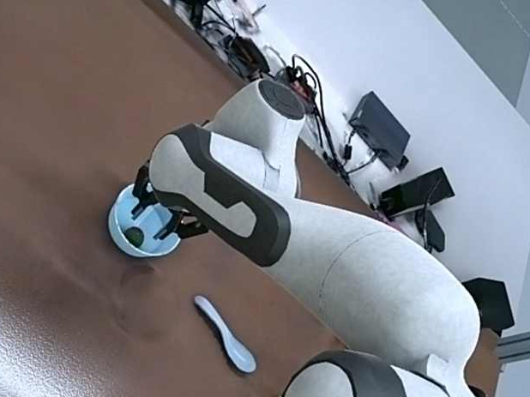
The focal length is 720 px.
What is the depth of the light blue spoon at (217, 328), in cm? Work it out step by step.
Real span ≈ 15.0 cm
Edge pixels: (194, 299), (252, 371)
Apparent span = sqrt((252 - 194)^2 + (371 - 299)^2) = 92 px
Depth = focal length * real span / apparent span = 720 * 15.0 / 92 = 117.4 cm
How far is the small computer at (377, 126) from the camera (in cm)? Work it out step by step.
Real span ≈ 15.4 cm
Edge pixels: (358, 104), (402, 155)
Apparent span = sqrt((402 - 358)^2 + (155 - 104)^2) = 67 px
Depth = focal length * real span / apparent span = 720 * 15.4 / 67 = 165.5 cm
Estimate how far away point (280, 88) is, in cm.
87.0
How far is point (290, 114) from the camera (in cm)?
84.6
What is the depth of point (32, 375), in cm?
96.1
